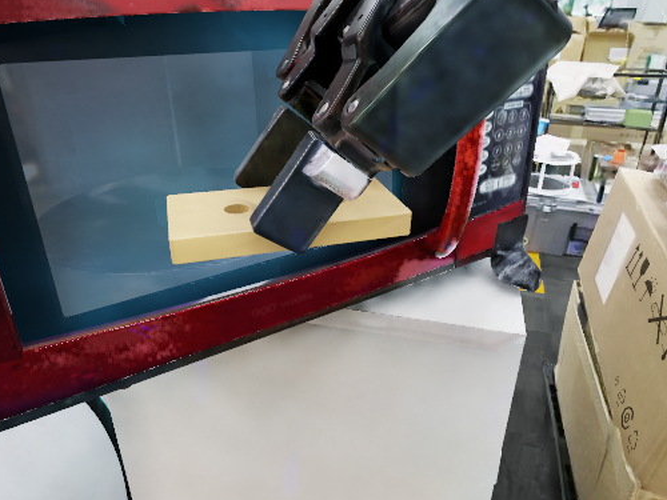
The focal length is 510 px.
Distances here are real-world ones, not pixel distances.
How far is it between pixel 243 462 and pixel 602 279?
1168mm

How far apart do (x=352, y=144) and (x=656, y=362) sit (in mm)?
1095

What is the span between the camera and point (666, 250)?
1.067m

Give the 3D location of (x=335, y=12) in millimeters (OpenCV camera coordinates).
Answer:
(1, -85, 181)

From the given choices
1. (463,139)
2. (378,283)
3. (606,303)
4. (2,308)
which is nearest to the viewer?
(2,308)

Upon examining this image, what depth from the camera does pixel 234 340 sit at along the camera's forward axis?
38.4cm

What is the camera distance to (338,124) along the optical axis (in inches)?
6.15

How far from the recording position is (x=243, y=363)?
0.550 metres

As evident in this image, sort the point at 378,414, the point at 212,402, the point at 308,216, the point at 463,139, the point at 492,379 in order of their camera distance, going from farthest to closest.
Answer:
the point at 212,402 → the point at 378,414 → the point at 492,379 → the point at 463,139 → the point at 308,216

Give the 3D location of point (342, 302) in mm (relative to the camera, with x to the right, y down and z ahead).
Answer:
(8, 44, 430)

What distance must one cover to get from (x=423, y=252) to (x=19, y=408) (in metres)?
0.323

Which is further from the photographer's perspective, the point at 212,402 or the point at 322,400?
the point at 212,402

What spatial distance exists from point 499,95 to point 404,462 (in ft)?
1.656

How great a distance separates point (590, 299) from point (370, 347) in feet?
3.944

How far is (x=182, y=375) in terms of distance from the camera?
582 millimetres

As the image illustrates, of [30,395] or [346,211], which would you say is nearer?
[346,211]

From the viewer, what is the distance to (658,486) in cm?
95.0

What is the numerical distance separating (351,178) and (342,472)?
1.684 feet

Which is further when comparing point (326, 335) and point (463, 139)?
point (326, 335)

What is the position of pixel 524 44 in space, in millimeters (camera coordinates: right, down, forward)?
(47, -51, 123)

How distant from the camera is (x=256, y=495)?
0.647 meters

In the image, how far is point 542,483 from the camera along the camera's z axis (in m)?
1.546

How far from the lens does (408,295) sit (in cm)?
50.5
